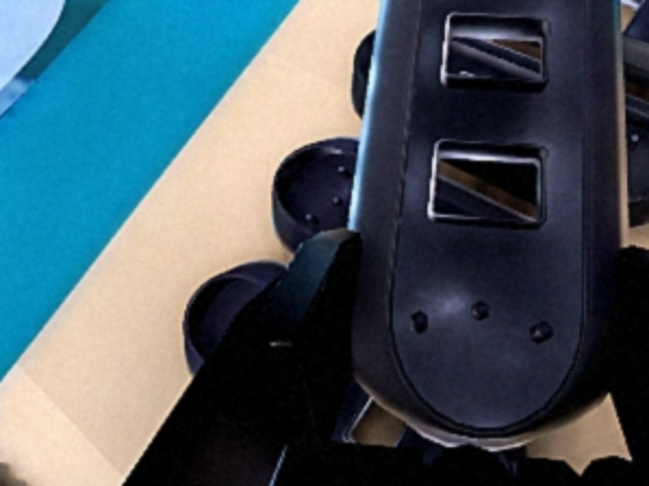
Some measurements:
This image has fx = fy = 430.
**Question:** Does the point at column 233, row 200 appear closer to the camera than the point at column 465, row 126 in this picture? True or false?
**Answer:** False.

**Question:** Does the point at column 493, row 165 appear closer to the camera than the point at column 619, row 118 in this picture? True or false?
**Answer:** False.

**Question:** Tell me how far into the scene the point at column 550, row 155 sits, measured from the camera. (in centimeters) Use a full sentence.
**Answer:** The photo places the point at column 550, row 155 at a depth of 9.5 cm.

